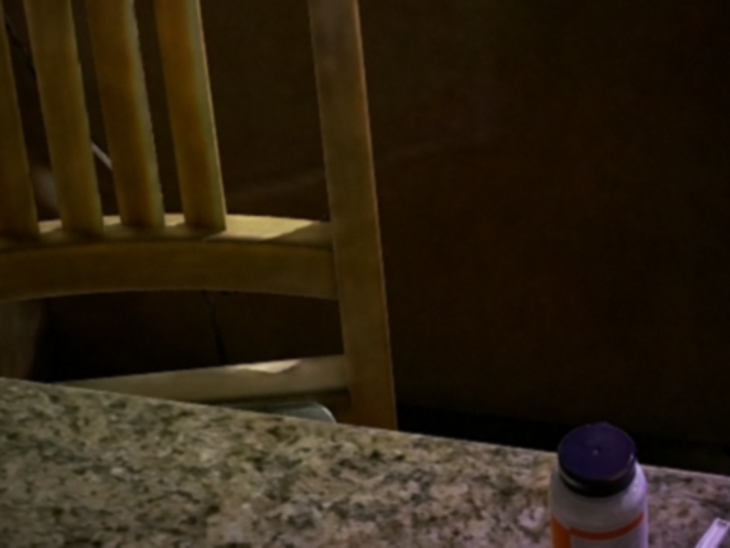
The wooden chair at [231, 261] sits 7.4 feet from the camera.
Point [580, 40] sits 8.5 feet from the camera.
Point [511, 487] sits 5.7 feet from the camera.
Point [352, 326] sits 7.4 feet from the camera.
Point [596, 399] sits 9.5 feet from the camera.
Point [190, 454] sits 5.8 feet from the camera.
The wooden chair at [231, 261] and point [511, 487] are 1.8 feet apart.
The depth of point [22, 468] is 5.8 feet.
